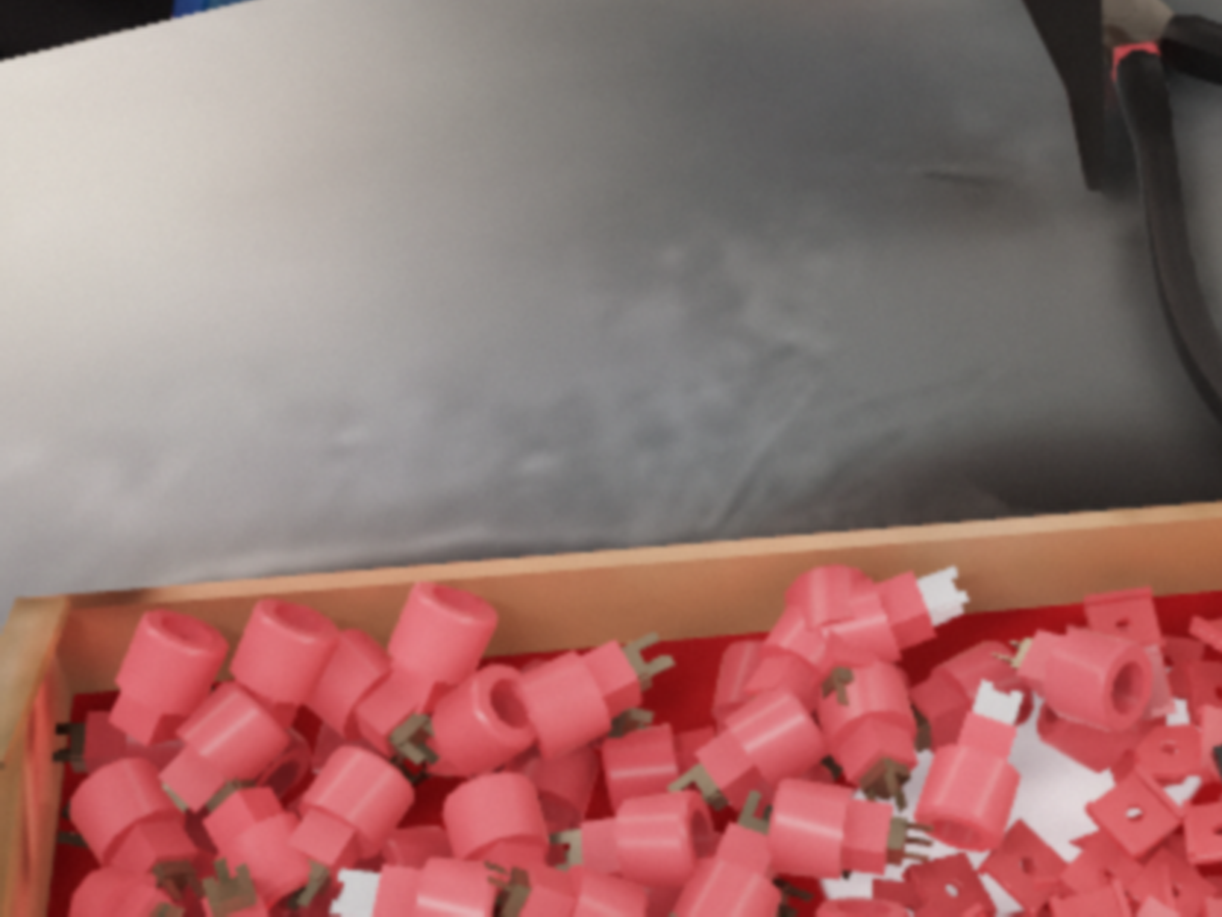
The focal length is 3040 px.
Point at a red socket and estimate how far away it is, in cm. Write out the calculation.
Pixel: (362, 780)
Edges: (285, 908), (384, 760)
Apparent span = √((384 - 285)² + (908 - 760)²) = 178 px
Real span ≈ 3.2 cm
Distance from the camera = focal length × real span / apparent span = 3040 × 3.2 / 178 = 54.7 cm
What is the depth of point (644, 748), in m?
0.578
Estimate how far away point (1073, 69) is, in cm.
63.4
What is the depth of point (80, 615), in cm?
57.6
